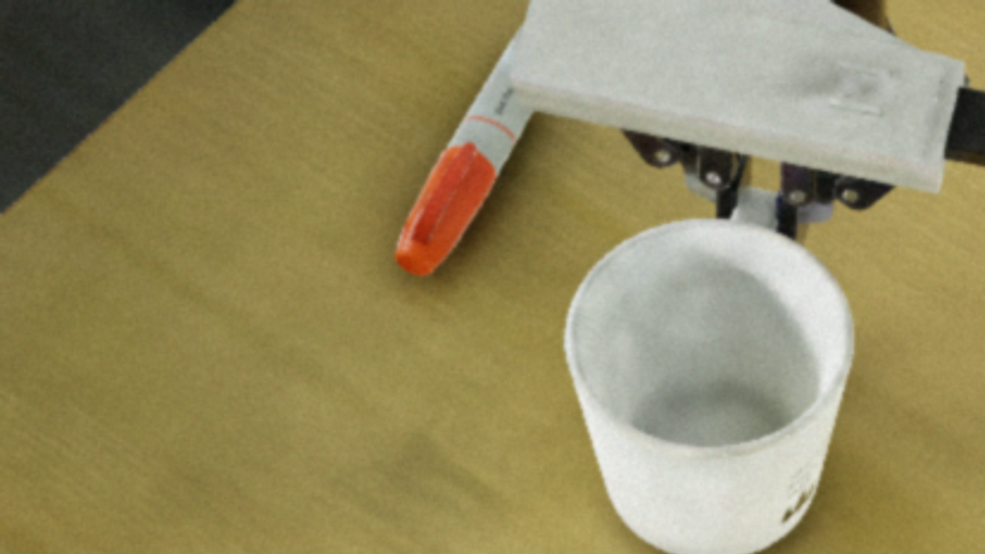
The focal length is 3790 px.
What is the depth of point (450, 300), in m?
1.37
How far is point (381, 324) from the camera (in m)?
1.37
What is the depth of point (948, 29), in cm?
144.3
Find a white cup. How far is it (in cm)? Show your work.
Position in the image: (736, 419)
Endpoints: (656, 228), (785, 532)
Size in the image = √((785 − 656)² + (532 − 228)²) = 330 px
Actual size ≈ 11.4 cm
Distance = focal length × actual size ÷ size in the image = 3790 × 11.4 ÷ 330 = 130.9 cm
